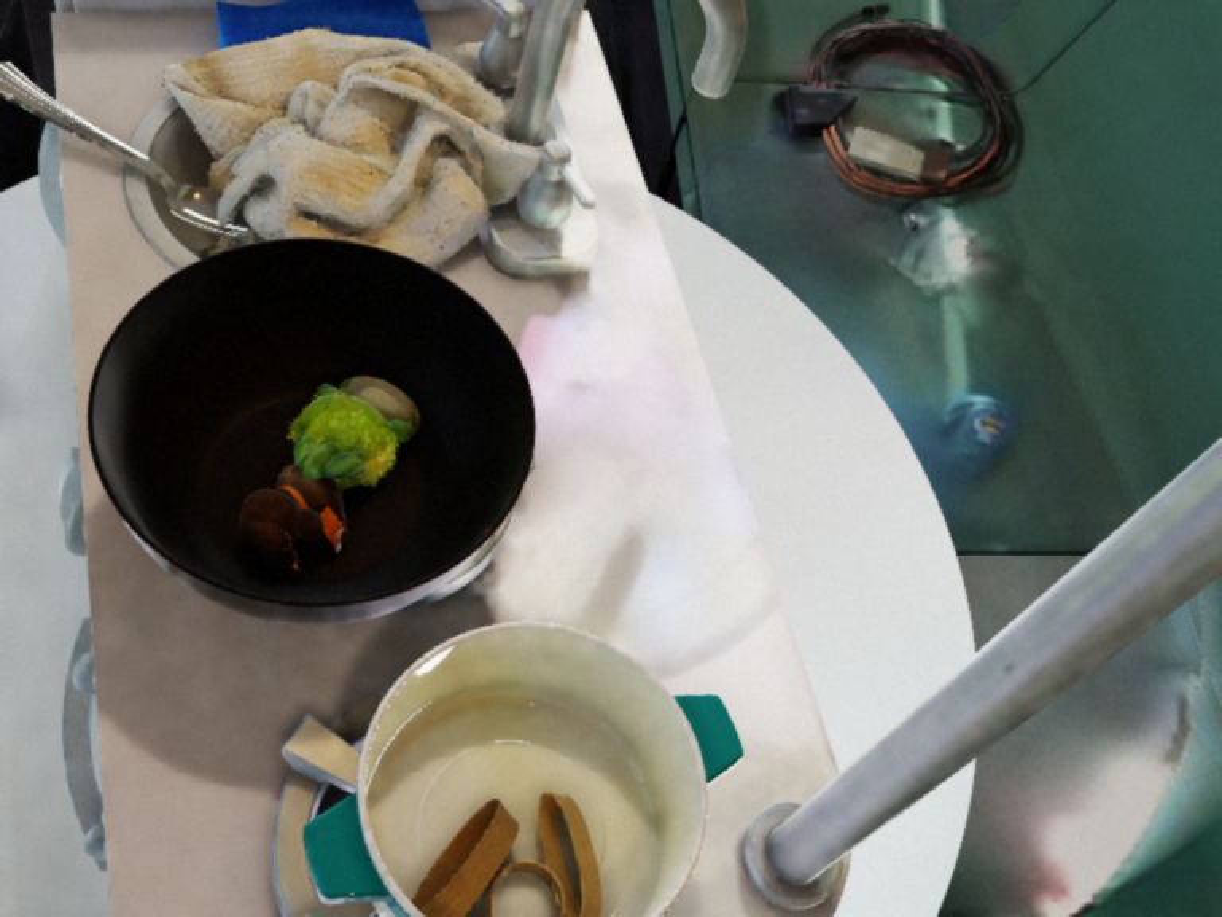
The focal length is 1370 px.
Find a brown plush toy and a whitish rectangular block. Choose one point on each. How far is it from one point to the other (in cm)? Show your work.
Brown plush toy: at (269, 511), depth ≈ 54.7 cm
Whitish rectangular block: at (866, 147), depth ≈ 189.0 cm
Offset across the image ≈ 66.2 cm
Depth offset = 189.0 - 54.7 = 134.3 cm
Distance = √(offset across the image² + depth offset²) = √(66.2² + 134.3²) = 149.7 cm
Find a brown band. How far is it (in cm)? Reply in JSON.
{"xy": [451, 885], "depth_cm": 48.7}
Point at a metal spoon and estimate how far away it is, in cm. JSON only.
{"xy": [179, 202], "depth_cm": 69.3}
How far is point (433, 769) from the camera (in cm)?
53.5
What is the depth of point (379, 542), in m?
0.58
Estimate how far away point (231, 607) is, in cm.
50.9
